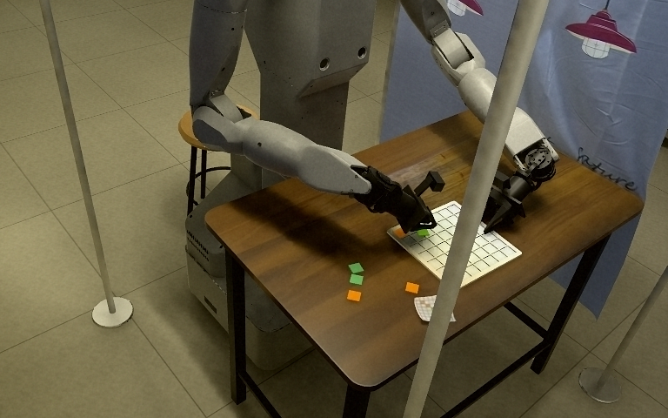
what's the real distance the stool at pixel <183, 124> to point <128, 312>
[metres] Roughly is fine. Taking depth into account, the stool at pixel <183, 124> and point <128, 312> are 0.7 m apart.
Say how much deeper the stool at pixel <183, 124> sits than point <612, 225>. [metres] Roughly is fine. Compared with point <612, 225>, the stool at pixel <183, 124> is farther from the lens by 0.7 m.
I need to know which of point <38, 303> and point <472, 253> is farther from the camera. Of point <38, 303> and point <472, 253>, the one sitting further away is point <38, 303>.
What depth would a depth sensor at the camera report for point <128, 312>? [metres] Roughly is fine. Point <128, 312> has a depth from the camera of 2.1 m.
